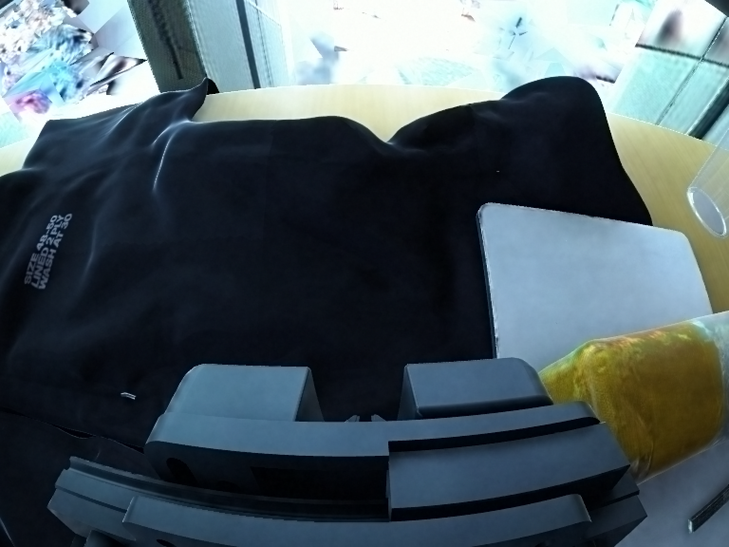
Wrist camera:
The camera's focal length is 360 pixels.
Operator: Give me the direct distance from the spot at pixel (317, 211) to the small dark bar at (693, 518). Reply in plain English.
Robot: The spot at pixel (317, 211) and the small dark bar at (693, 518) are 29.2cm apart.
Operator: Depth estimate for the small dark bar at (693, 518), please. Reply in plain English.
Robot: Relative to the camera, the small dark bar at (693, 518) sits at a depth of 11.5cm.
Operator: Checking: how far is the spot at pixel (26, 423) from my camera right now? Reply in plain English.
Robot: From where the picture was taken, the spot at pixel (26, 423) is about 14.4cm away.
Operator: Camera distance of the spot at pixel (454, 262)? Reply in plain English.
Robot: Measured from the camera, the spot at pixel (454, 262) is 20.3cm away.
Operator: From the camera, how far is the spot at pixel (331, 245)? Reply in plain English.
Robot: Seen from the camera, the spot at pixel (331, 245) lies at a depth of 18.9cm.
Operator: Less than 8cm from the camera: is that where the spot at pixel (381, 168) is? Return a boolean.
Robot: false
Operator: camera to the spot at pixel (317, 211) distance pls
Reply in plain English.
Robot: From the viewpoint of this photo, the spot at pixel (317, 211) is 18.3cm away.
